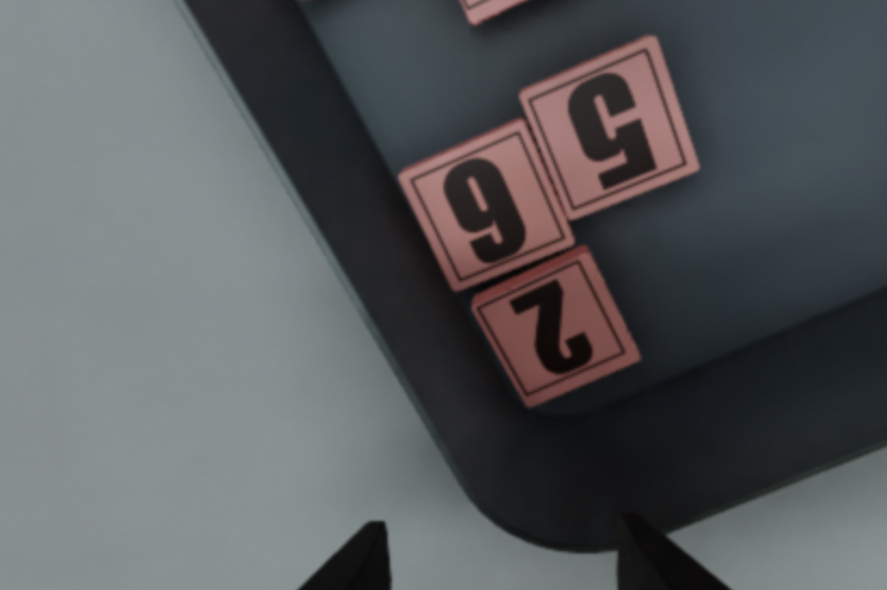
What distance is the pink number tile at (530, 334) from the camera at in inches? 6.2 in
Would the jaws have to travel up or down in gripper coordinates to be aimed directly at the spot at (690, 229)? Up
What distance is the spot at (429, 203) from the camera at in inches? 5.9 in
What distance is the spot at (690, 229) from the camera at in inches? 6.1 in
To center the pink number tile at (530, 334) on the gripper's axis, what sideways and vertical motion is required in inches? Right 0.3 in; up 0.5 in
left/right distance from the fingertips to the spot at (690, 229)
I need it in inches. Right 1.7 in
